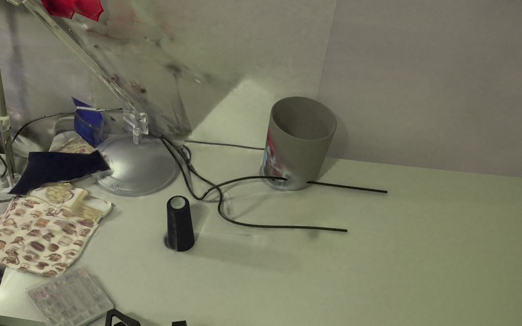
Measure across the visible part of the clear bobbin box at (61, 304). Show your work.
Physical span ≈ 12.1 cm
Edges: (40, 316), (98, 283)
Apparent span = sqrt((98 - 40)^2 + (316 - 283)^2) = 67 px
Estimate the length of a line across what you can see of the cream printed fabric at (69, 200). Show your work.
Physical span ≈ 16.0 cm
Edges: (37, 187), (105, 215)
Apparent span = sqrt((105 - 37)^2 + (215 - 187)^2) = 74 px
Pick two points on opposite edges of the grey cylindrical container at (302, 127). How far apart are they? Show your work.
Physical span ≈ 21.0 cm
Edges: (291, 190), (307, 97)
Apparent span = sqrt((307 - 291)^2 + (190 - 97)^2) = 94 px
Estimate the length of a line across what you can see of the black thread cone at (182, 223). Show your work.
Physical span ≈ 4.9 cm
Edges: (167, 223), (192, 223)
Apparent span = 192 - 167 = 25 px
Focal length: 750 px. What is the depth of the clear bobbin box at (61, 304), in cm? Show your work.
Distance from the camera = focal length * physical span / apparent span = 750 * 12.1 / 67 = 135.4 cm
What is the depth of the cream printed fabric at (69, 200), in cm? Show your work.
Distance from the camera = focal length * physical span / apparent span = 750 * 16.0 / 74 = 162.2 cm
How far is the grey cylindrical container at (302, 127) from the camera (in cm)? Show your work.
Distance from the camera = focal length * physical span / apparent span = 750 * 21.0 / 94 = 167.6 cm
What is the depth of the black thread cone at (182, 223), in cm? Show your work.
Distance from the camera = focal length * physical span / apparent span = 750 * 4.9 / 25 = 147.0 cm
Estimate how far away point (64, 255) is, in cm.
148.8
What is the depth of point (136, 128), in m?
1.670
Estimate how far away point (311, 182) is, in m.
1.680
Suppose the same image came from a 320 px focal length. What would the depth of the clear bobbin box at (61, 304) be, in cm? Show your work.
Distance from the camera = focal length * physical span / apparent span = 320 * 12.1 / 67 = 57.8 cm
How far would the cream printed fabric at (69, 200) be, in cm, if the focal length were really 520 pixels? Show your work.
Distance from the camera = focal length * physical span / apparent span = 520 * 16.0 / 74 = 112.4 cm
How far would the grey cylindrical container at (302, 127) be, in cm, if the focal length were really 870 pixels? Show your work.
Distance from the camera = focal length * physical span / apparent span = 870 * 21.0 / 94 = 194.4 cm
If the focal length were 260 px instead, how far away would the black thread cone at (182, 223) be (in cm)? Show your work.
Distance from the camera = focal length * physical span / apparent span = 260 * 4.9 / 25 = 51.0 cm
